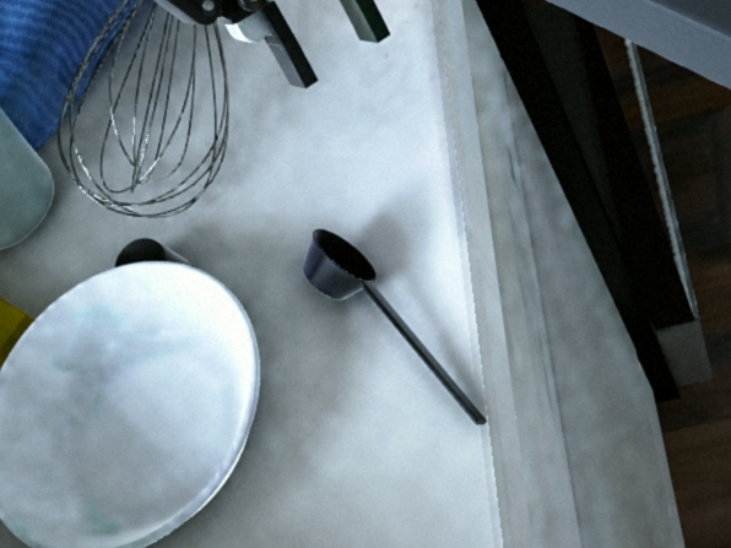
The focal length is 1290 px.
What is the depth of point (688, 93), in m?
1.654
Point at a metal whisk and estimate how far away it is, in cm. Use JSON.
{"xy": [137, 179], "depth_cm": 61.4}
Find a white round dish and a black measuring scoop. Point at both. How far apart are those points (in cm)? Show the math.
White round dish: pixel (107, 401), depth ≈ 60.2 cm
Black measuring scoop: pixel (334, 265), depth ≈ 56.2 cm
Offset in the image plane ≈ 12.5 cm
Depth offset = 60.2 − 56.2 = 4.0 cm
Total distance = √(offset in the image plane² + depth offset²) = √(12.5² + 4.0²) = 13.1 cm
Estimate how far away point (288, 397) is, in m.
0.576
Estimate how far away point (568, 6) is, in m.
0.280
